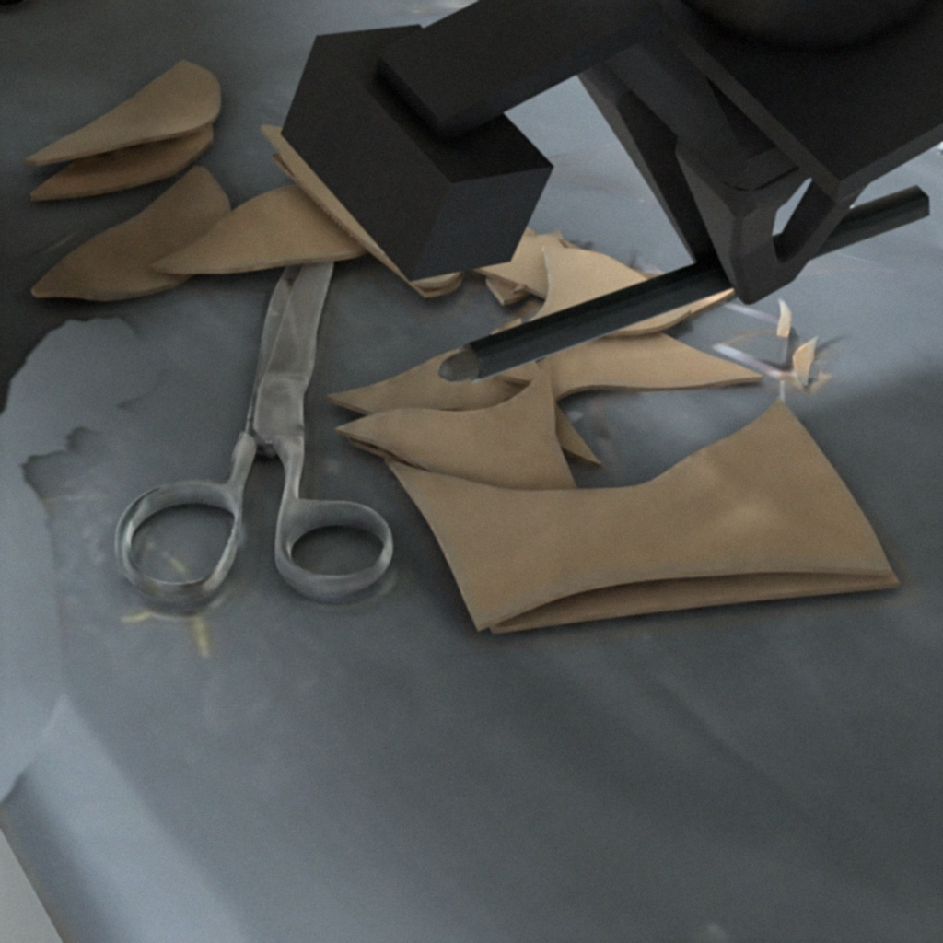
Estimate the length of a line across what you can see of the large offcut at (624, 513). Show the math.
Physical span ≈ 10.3 cm
Edges: (437, 539), (845, 484)
Apparent span = sqrt((845 - 437)^2 + (539 - 484)^2) = 412 px
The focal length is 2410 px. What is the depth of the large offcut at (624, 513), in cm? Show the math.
Distance = focal length * physical span / apparent span = 2410 * 10.3 / 412 = 60.2 cm
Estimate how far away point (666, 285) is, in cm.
52.2
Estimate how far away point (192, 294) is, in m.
0.697
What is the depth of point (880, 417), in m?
0.645
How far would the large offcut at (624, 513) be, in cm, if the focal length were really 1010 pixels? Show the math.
Distance = focal length * physical span / apparent span = 1010 * 10.3 / 412 = 25.2 cm
